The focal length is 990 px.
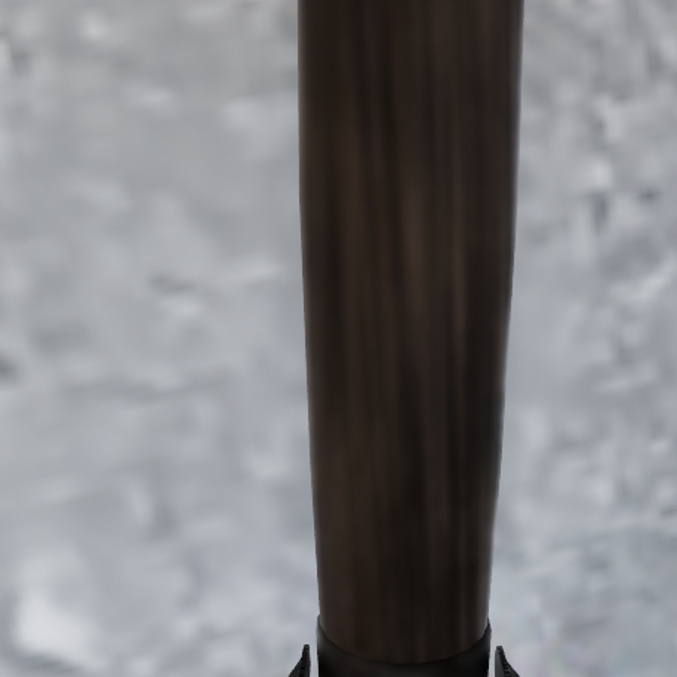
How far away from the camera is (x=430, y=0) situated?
0.104 meters

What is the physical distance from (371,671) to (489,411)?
0.037 m

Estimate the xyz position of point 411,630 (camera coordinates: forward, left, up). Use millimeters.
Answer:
(122, -9, -37)

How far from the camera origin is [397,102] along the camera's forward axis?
4.17 inches

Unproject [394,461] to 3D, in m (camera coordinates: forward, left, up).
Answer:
(0.116, -0.007, -0.015)

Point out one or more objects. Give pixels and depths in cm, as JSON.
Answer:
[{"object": "wooden handled knife", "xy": [397, 400], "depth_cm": 11.4}]

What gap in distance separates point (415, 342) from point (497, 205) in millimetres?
18

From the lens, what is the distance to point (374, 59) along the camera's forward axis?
0.106 meters

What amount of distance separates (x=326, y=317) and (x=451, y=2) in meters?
0.037

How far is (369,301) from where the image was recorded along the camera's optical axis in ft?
0.368

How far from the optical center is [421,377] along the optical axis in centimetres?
11.3

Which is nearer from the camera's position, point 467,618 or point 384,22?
point 384,22

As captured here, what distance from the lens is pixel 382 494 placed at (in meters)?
0.118

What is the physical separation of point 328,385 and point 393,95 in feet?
0.114

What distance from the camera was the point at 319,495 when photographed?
4.92 inches

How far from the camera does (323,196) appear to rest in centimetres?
11.3
